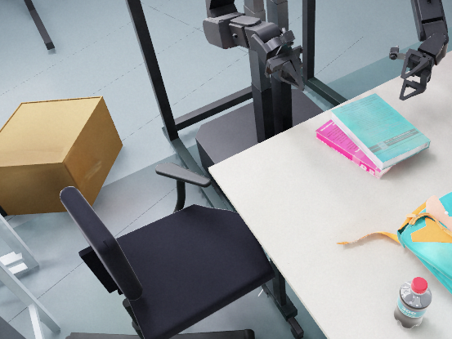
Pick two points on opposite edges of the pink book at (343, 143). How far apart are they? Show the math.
Real size ≈ 23.9 cm
Endpoints: (320, 126), (384, 173)
Apparent size = √((384 − 320)² + (173 − 126)²) = 79 px
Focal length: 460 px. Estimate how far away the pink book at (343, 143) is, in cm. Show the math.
Depth = focal length × real size ÷ apparent size = 460 × 23.9 ÷ 79 = 139.2 cm
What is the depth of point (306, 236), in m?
1.174
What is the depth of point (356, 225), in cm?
118.3
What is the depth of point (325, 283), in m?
1.082
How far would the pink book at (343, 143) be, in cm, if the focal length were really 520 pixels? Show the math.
Depth = focal length × real size ÷ apparent size = 520 × 23.9 ÷ 79 = 157.3 cm
